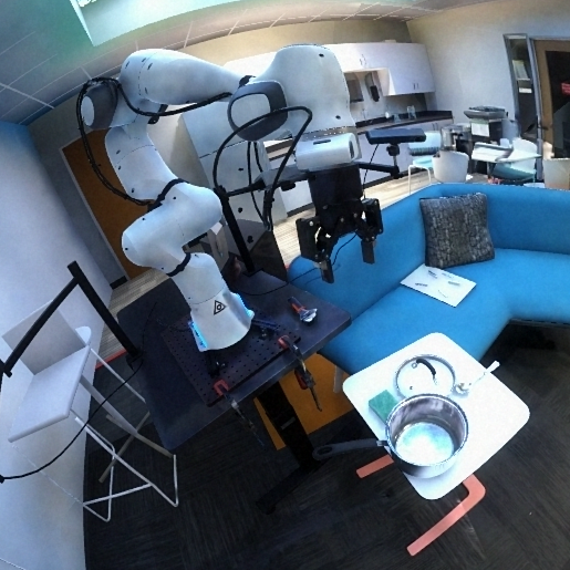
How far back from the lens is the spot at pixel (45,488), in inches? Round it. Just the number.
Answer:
42
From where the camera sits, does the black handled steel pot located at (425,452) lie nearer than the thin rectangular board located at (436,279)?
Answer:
yes
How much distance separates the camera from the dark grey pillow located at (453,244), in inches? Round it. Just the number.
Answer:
53
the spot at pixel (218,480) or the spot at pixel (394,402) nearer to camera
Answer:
spot at pixel (394,402)
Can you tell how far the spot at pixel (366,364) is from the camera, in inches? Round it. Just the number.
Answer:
43
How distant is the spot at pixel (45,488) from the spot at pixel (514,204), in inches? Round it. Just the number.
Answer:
114
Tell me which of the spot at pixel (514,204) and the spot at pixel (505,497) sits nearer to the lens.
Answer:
spot at pixel (505,497)
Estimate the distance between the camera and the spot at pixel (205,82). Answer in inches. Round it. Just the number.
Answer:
19
